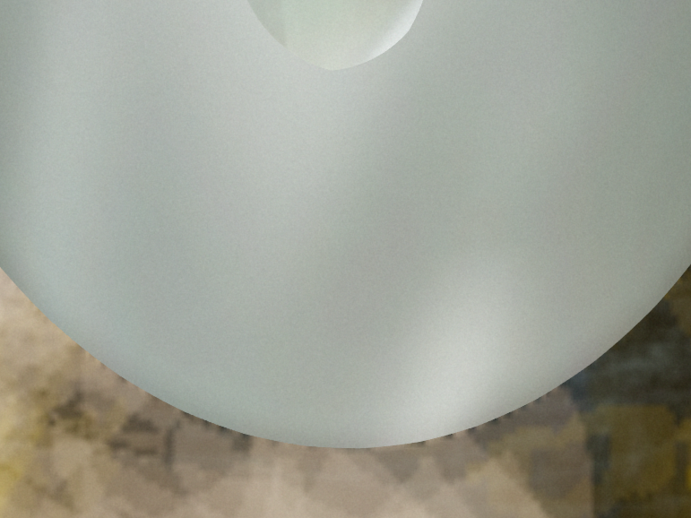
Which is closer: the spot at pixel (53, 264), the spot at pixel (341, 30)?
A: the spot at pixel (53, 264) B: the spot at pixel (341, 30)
A

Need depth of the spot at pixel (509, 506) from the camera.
0.7 inches.

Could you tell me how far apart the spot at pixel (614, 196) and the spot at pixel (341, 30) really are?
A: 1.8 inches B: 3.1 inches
B

